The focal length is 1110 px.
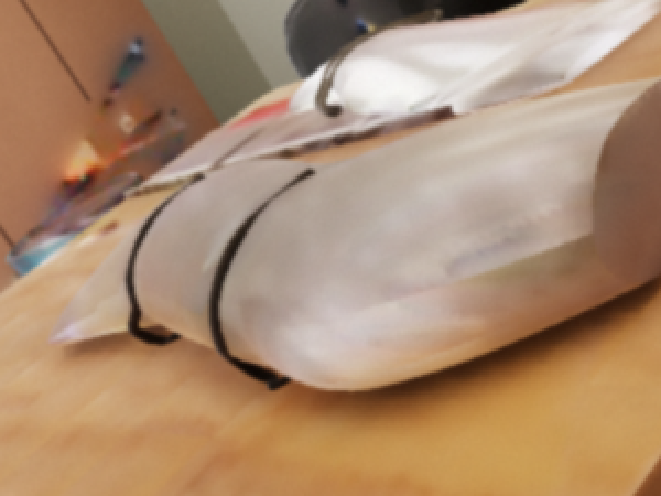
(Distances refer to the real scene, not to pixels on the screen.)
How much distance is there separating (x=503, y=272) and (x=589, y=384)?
0.027 m

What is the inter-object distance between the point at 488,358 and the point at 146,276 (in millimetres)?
136

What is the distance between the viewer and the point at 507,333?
220mm

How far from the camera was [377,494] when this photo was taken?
211 mm

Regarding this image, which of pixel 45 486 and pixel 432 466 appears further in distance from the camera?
pixel 45 486

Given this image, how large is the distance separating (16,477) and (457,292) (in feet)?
0.583

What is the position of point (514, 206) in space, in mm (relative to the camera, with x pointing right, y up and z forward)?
(36, 8, 214)

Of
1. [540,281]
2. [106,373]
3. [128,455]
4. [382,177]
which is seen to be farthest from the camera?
[106,373]

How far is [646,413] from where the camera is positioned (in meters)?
0.185

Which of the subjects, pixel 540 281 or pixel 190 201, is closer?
pixel 540 281

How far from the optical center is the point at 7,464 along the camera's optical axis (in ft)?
1.148

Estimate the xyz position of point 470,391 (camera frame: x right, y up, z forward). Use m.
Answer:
(0.029, -0.029, 0.226)

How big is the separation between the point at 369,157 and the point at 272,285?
3.8cm

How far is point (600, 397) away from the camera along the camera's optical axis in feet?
0.647

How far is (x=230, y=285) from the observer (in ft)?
0.878

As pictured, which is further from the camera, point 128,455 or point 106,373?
point 106,373

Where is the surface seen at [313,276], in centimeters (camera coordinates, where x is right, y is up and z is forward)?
(-0.3, -0.6, 23.4)

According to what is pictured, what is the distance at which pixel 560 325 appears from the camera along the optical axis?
22.9 cm

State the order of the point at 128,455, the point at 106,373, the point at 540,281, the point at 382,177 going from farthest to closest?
the point at 106,373, the point at 128,455, the point at 382,177, the point at 540,281

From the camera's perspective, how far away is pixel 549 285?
0.211 m

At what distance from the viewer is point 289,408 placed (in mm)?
268

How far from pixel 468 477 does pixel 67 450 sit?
0.167 m

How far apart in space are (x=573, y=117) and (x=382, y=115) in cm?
25.3
